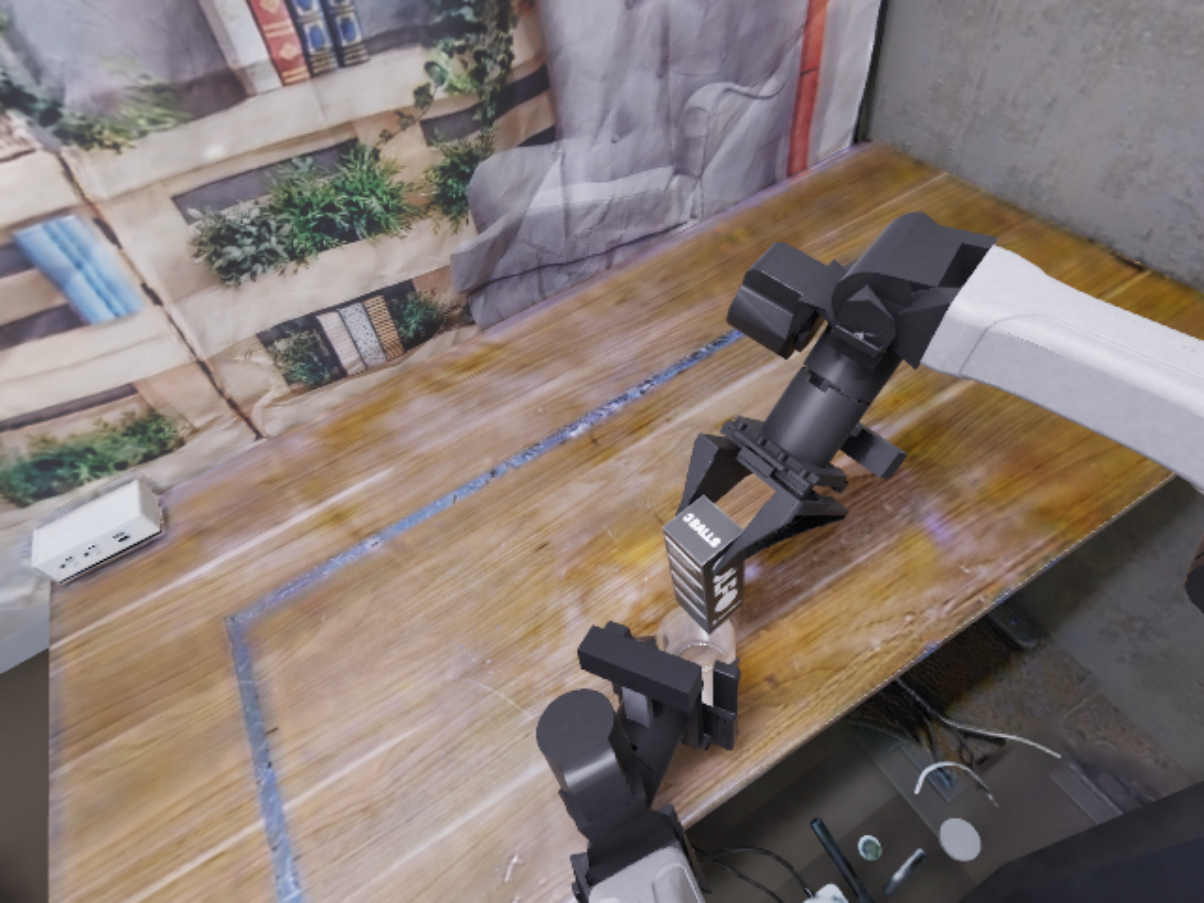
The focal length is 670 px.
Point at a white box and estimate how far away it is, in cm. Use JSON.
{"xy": [83, 548], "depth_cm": 86.9}
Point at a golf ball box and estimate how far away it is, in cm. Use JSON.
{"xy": [706, 602], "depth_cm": 52.1}
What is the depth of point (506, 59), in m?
0.81
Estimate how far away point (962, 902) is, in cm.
118.4
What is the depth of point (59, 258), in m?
0.70
